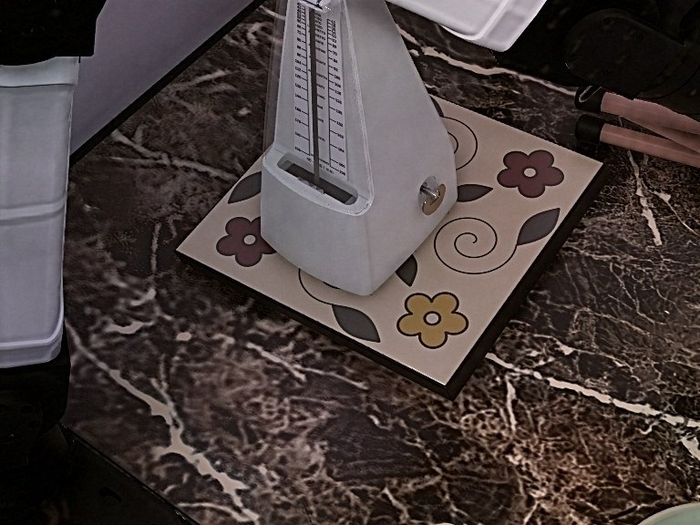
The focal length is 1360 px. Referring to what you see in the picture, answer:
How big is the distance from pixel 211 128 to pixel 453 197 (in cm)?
19.7

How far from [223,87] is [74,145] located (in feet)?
0.403

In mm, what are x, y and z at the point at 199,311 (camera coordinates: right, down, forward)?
(-96, 31, 866)

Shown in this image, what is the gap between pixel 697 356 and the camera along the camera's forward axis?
2.660 feet

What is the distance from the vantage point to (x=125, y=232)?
2.999 ft

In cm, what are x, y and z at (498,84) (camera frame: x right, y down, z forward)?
(10.6, -12.7, 97.1)

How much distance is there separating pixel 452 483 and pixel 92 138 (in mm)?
419

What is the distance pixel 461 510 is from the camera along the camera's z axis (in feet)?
2.496

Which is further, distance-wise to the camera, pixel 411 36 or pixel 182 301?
pixel 411 36

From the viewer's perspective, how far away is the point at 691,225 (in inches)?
34.41

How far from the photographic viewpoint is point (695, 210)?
34.72 inches

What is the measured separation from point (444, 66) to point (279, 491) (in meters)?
0.360

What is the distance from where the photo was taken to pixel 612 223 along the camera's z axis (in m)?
0.881

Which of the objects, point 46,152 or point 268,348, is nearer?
point 46,152

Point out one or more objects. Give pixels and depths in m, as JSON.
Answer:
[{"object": "white metronome", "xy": [344, 250], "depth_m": 0.819}, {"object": "floral tile", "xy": [488, 263], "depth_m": 0.847}]

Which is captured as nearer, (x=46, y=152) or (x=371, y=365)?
(x=46, y=152)

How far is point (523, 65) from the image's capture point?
1.965 ft

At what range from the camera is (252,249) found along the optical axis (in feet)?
2.867
